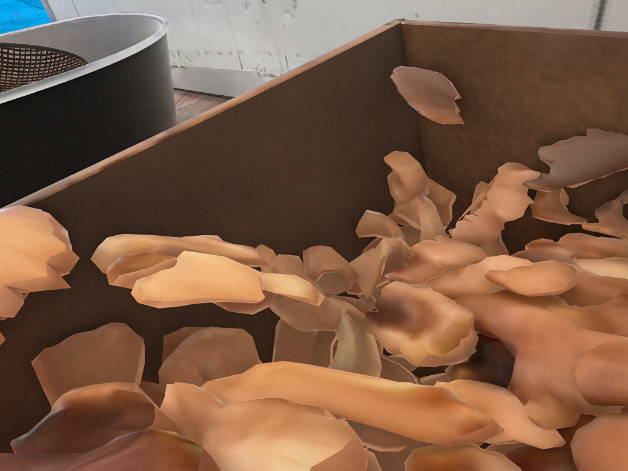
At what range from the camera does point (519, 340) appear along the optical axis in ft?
0.464

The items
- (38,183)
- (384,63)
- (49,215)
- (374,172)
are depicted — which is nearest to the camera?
(49,215)

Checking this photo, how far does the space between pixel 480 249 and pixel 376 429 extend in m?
0.100

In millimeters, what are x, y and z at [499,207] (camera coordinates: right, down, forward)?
(94, -15, 196)

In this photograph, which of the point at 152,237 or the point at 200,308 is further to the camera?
the point at 200,308

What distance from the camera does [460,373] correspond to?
14.7 centimetres

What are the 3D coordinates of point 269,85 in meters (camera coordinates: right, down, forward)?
(-0.020, -0.067, 0.172)

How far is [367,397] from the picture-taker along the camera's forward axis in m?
0.119

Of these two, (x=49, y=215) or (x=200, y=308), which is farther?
(x=200, y=308)

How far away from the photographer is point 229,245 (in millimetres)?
138

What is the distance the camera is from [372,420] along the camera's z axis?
0.370ft

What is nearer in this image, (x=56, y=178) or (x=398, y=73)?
(x=398, y=73)

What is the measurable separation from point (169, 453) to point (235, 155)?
122mm

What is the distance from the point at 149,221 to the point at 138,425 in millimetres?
82

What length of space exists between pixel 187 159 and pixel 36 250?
67mm

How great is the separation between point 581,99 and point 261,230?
6.30 inches

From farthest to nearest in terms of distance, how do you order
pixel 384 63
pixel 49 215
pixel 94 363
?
pixel 384 63
pixel 94 363
pixel 49 215

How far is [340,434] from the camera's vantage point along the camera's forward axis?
0.090m

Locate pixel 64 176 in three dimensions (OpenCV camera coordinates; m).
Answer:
(-0.177, -0.042, 0.275)

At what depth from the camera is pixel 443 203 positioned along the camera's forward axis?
220mm

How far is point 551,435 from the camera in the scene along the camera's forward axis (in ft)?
0.404

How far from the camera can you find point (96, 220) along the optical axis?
142 mm

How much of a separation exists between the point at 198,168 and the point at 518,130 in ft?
0.538
